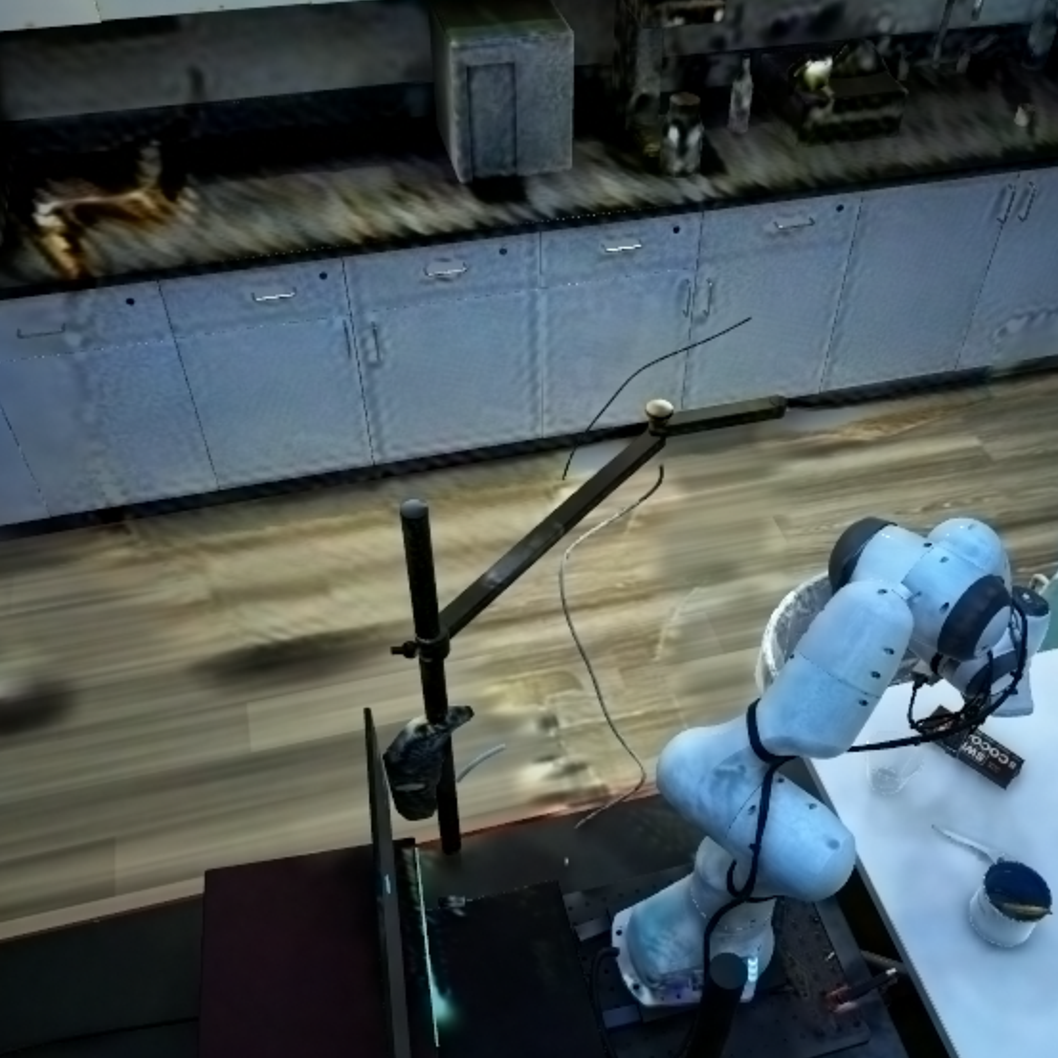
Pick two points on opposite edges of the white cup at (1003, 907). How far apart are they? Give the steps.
True span ≈ 12.3 cm
Endpoints: (981, 934), (1034, 870)
Apparent span = √((1034 − 981)² + (934 − 870)²) = 83 px
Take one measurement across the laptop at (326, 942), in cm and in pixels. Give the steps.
True span ≈ 29.3 cm
Endpoints: (200, 953), (426, 935)
Apparent span = √((426 − 200)² + (953 − 935)²) = 227 px
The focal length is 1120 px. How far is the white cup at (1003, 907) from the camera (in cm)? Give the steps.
Distance from the camera = focal length × true span ÷ apparent span = 1120 × 12.3 ÷ 83 = 166.0 cm
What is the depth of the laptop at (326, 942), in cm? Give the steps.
Distance from the camera = focal length × true span ÷ apparent span = 1120 × 29.3 ÷ 227 = 144.6 cm
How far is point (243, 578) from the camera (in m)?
3.082
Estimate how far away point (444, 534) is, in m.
3.212
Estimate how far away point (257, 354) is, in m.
2.867
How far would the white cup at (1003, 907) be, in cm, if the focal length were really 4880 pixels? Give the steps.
Distance from the camera = focal length × true span ÷ apparent span = 4880 × 12.3 ÷ 83 = 723.2 cm
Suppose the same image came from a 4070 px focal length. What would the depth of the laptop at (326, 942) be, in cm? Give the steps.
Distance from the camera = focal length × true span ÷ apparent span = 4070 × 29.3 ÷ 227 = 525.3 cm
